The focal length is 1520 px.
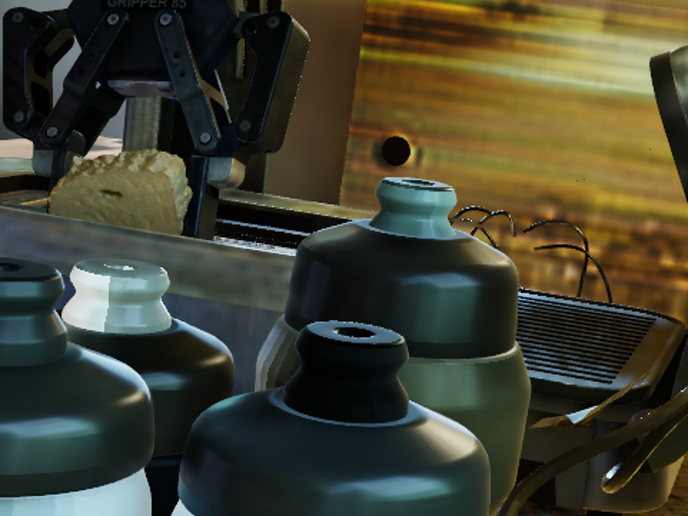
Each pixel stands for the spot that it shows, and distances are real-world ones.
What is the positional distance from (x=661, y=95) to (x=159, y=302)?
0.517 metres

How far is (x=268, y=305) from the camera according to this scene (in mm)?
607

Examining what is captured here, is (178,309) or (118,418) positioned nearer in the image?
(118,418)

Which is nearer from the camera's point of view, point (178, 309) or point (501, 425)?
point (501, 425)

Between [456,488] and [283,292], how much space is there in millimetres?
308

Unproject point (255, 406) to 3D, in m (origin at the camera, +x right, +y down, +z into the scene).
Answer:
(-0.018, 0.031, 0.318)

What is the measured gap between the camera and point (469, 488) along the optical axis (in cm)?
30.7

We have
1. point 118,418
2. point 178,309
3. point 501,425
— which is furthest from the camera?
point 178,309

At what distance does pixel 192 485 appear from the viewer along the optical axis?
1.016 ft

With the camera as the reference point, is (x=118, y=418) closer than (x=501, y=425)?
Yes

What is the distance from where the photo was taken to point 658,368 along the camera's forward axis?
96.8cm

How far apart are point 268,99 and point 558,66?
75.3 cm

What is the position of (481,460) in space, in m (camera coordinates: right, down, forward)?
(0.029, 0.042, 0.315)

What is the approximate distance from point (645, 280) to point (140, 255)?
81.2cm

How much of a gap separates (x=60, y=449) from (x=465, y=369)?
0.365ft

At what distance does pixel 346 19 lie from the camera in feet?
4.813

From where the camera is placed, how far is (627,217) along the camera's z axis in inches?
53.46

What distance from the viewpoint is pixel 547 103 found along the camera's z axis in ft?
4.518

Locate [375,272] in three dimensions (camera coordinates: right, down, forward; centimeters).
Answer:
(0.8, 0.4, 37.5)

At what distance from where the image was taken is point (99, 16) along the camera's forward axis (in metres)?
0.697

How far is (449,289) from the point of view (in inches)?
14.75

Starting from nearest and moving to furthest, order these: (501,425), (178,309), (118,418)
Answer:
(118,418) → (501,425) → (178,309)

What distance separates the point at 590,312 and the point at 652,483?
0.801 ft
